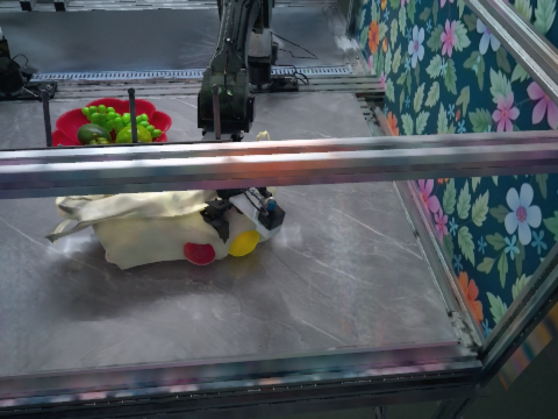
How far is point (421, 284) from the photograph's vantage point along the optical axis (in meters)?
0.829

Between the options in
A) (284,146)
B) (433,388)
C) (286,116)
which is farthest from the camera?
(286,116)

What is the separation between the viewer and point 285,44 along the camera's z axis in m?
1.402

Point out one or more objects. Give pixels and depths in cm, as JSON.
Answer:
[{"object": "red fruit", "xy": [202, 253], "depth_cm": 80.0}, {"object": "yellow fruit", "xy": [250, 238], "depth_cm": 81.9}]

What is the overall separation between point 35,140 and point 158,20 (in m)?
0.629

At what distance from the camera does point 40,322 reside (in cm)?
74.3

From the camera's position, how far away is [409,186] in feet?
3.525

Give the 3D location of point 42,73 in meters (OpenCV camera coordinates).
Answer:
(-0.617, -0.353, 1.241)

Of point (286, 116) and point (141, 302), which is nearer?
point (141, 302)

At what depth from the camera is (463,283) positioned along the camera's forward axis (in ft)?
2.914

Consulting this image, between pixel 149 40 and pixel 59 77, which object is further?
pixel 149 40

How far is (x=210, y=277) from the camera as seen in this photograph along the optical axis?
81.8cm

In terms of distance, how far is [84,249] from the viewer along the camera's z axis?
2.781ft

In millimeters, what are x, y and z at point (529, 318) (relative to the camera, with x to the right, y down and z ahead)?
(333, 145, 651)

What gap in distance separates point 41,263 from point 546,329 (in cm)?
79.2

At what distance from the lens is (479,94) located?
2.672 ft

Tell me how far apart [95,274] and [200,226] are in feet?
0.653

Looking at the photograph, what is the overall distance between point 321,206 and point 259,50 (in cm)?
38.9
